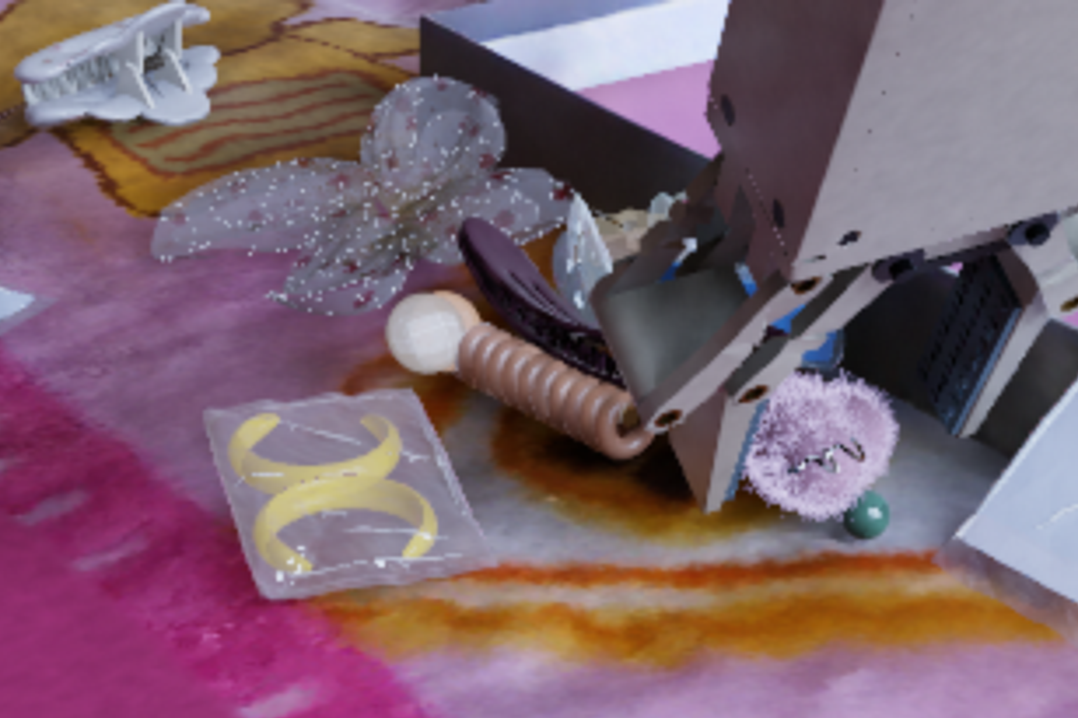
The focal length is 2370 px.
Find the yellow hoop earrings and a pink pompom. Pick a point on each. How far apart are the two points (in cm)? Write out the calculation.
Yellow hoop earrings: at (292, 474), depth ≈ 53.9 cm
Pink pompom: at (813, 443), depth ≈ 52.1 cm
Difference across the image ≈ 11.7 cm
Depth difference = 53.9 − 52.1 = 1.8 cm
Distance = √(difference across the image² + depth difference²) = √(11.7² + 1.8²) = 11.8 cm
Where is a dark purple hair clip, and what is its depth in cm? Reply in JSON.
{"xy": [537, 313], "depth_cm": 59.2}
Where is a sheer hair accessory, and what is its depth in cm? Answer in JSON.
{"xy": [435, 134], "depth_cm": 69.8}
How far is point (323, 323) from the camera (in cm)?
63.6
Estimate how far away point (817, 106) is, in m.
0.382
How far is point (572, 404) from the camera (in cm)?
57.0
